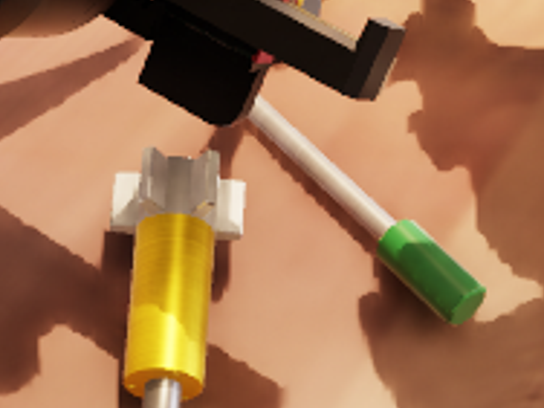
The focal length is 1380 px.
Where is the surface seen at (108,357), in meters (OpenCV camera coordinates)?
(-0.042, 0.039, 0.349)

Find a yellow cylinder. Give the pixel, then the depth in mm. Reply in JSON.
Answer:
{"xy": [157, 204], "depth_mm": 347}

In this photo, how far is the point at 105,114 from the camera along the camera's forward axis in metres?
0.40

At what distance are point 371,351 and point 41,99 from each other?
0.13 metres

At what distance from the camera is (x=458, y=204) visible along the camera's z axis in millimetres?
392

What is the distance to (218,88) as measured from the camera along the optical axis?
1.043 ft

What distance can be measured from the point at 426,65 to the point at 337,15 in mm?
34

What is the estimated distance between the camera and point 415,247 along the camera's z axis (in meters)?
0.36

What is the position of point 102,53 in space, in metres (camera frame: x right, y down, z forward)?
(-0.051, -0.046, 0.420)

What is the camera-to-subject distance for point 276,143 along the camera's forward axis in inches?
15.59

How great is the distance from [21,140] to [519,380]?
0.508 ft

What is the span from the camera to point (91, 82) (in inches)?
16.21

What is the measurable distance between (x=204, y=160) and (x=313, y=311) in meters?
0.05

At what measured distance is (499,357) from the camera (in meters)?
0.36

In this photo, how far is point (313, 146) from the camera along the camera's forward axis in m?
0.39
